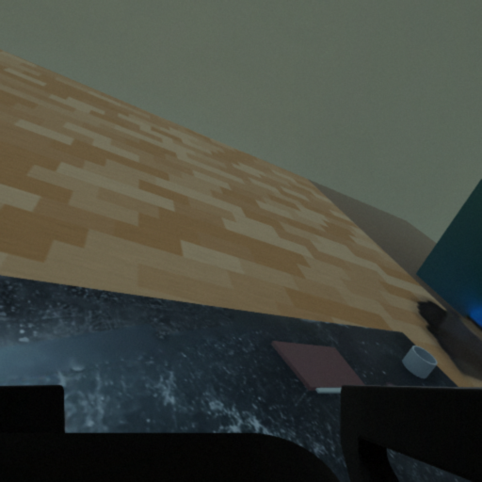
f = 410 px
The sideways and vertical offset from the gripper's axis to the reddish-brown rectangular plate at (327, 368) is 8.3 cm to the right and 7.8 cm down.
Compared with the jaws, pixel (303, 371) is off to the right.
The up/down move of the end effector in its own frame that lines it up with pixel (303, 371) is 7.4 cm down.
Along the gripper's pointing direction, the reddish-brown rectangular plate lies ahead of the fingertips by 24.9 cm.
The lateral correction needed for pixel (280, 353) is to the right.
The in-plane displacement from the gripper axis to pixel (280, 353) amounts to 4.2 cm to the right and 6.3 cm down.
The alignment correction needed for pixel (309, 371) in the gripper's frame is 6.5 cm to the right and 7.5 cm down.
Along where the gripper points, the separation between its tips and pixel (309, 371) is 23.4 cm.
